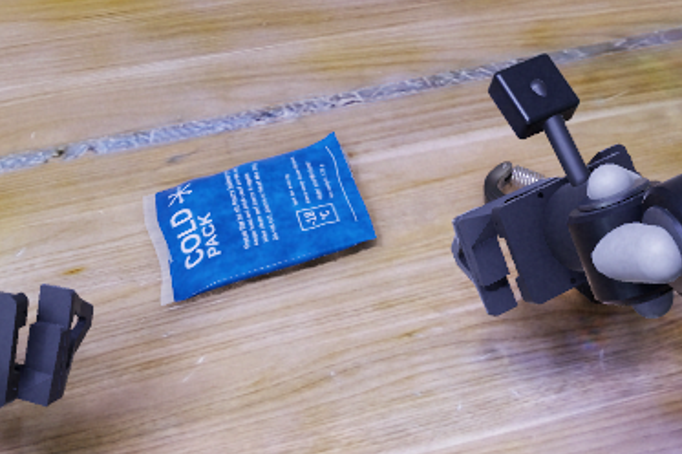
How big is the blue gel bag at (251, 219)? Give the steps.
Physical size ≈ 16.3 cm
Endpoints: (155, 251), (356, 185)
Size in pixels = √((356 - 155)² + (251 - 185)²) = 212 px
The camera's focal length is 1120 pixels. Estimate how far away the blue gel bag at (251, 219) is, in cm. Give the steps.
Depth = focal length × physical size / size in pixels = 1120 × 16.3 / 212 = 86.1 cm
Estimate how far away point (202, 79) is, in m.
1.02
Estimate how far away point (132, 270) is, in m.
0.85
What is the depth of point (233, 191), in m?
0.89
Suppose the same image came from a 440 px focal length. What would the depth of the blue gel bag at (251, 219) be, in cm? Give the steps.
Depth = focal length × physical size / size in pixels = 440 × 16.3 / 212 = 33.8 cm
